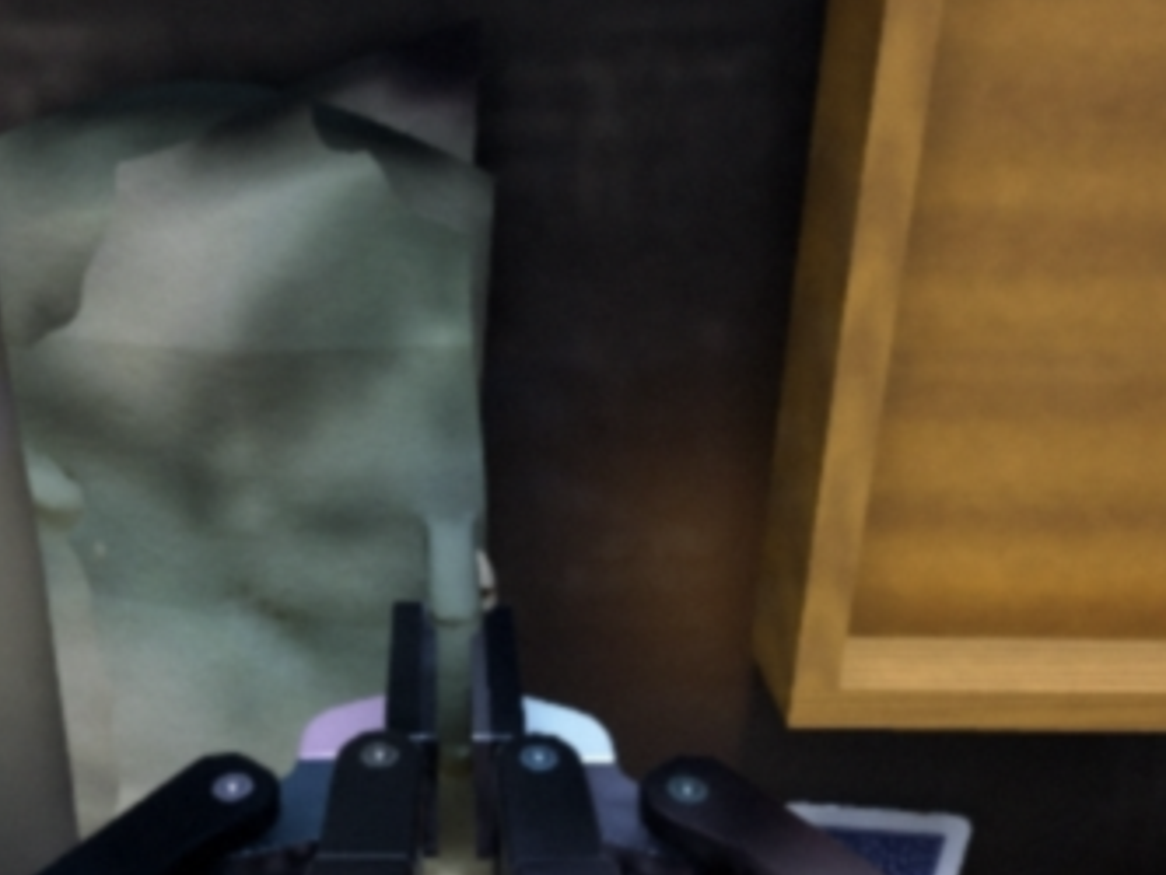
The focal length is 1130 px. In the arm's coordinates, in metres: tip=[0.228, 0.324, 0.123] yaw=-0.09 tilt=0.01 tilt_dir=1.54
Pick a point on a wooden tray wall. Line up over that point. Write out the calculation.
Wooden tray wall: at (852, 127)
Spot straight below the gripper: (452, 575)
Error right in the picture ≈ 0.060 m
Error up in the picture ≈ 0.088 m
Picture right, in the arm's axes = (cos(yaw), sin(yaw)) = (cos(-0.09), sin(-0.09)) = (0.996, -0.090)
Picture up, in the arm's axes = (-sin(yaw), cos(yaw)) = (0.090, 0.996)
Move = error right · picture right + error up · picture up = 0.060 · (0.996, -0.090) + 0.088 · (0.090, 0.996) = (0.068, 0.082) m
Target = tip + move = (0.228, 0.324) + (0.068, 0.082) = (0.296, 0.406) m
Distance to move = √(0.068² + 0.082²) = 0.107 m
Lined up before the move (within 0.02 m)? 0.107 ≥ 0.02, so no
